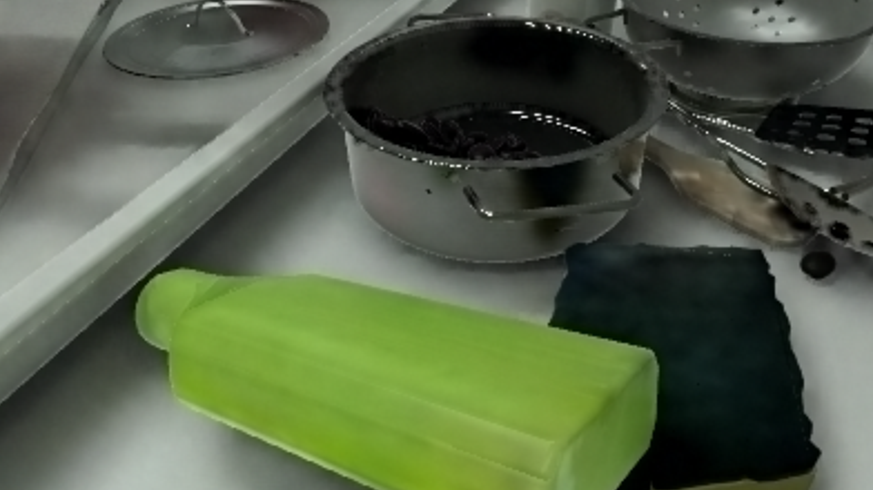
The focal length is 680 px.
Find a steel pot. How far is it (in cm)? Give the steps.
Location: (468, 208)
Endpoints: (345, 138), (645, 138)
Span in the image = 645 - 345 = 300 px
Actual span ~ 7.7 cm
Distance = focal length * actual span / span in the image = 680 * 7.7 / 300 = 17.5 cm
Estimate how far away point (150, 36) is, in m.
0.318
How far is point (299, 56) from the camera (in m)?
0.299
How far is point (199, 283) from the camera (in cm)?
15.4
